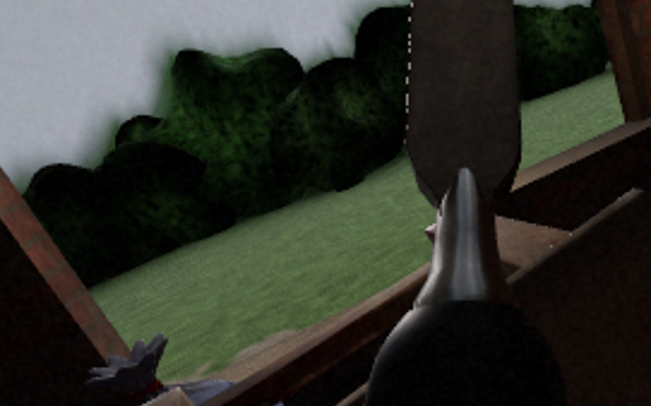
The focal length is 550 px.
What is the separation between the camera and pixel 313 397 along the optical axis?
5.796ft

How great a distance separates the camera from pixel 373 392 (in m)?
0.065

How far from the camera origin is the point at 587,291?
0.638 feet

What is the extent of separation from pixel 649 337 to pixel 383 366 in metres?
0.189

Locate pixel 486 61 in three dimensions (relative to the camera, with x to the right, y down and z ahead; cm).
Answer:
(2.8, -2.4, 9.3)

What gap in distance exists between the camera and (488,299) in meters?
0.067

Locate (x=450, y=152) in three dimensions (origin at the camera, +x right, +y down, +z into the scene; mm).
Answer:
(20, -8, 85)

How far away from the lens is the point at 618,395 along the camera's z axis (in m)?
0.200

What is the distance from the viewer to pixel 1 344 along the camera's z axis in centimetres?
165.1

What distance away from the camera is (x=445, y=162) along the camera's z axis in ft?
0.276

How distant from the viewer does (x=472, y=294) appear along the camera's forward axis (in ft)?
0.220

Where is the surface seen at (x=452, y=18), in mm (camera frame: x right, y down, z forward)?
(24, -32, 100)

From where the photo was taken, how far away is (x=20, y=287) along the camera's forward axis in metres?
1.646
